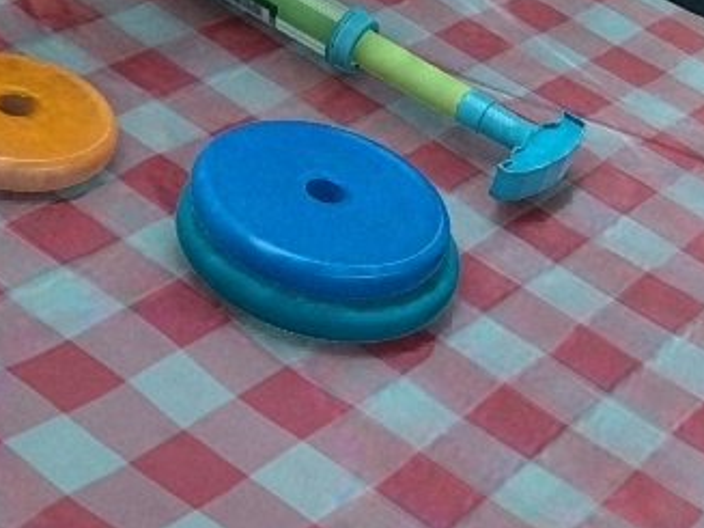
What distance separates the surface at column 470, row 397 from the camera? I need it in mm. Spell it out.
Seven hundred fourteen millimetres.

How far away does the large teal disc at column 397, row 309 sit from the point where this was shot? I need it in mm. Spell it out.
Seven hundred nineteen millimetres.

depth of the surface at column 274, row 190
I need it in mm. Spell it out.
Seven hundred thirty-three millimetres.

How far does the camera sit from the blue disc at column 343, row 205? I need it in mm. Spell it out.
Seven hundred thirty-seven millimetres.

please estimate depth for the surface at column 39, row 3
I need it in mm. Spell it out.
Eight hundred sixty-five millimetres.

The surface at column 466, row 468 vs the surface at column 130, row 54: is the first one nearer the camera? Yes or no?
Yes.

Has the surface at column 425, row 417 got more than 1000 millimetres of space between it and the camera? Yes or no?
No.

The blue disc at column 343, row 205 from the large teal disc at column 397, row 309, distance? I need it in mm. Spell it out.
Fifty millimetres.

